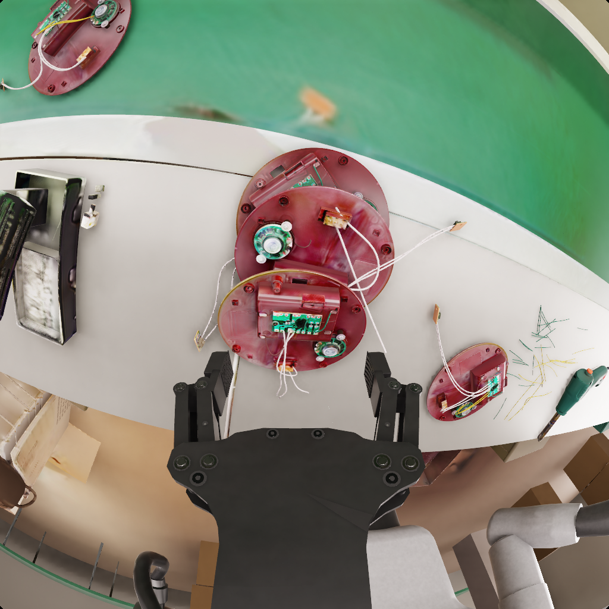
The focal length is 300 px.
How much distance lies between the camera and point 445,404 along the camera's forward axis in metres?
0.318

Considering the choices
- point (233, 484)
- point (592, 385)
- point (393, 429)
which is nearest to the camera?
point (233, 484)

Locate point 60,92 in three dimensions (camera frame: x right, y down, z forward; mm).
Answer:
(-222, -193, 152)

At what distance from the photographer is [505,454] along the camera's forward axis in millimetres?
962

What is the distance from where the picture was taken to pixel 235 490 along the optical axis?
80mm

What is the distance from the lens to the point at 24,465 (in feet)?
2.260

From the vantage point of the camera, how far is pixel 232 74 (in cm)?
18.0

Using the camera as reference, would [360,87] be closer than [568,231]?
Yes

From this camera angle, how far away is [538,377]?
34.9 centimetres

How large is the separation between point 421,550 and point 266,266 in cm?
38.7

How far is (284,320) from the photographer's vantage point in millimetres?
213

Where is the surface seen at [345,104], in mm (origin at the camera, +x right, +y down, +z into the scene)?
(33, -160, 198)

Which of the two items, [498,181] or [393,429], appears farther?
[498,181]

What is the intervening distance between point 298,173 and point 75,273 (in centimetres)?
23.0

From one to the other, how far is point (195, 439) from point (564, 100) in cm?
46.7

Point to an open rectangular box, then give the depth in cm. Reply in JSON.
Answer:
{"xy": [47, 222], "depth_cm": 19.7}

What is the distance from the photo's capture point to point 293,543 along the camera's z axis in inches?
2.54
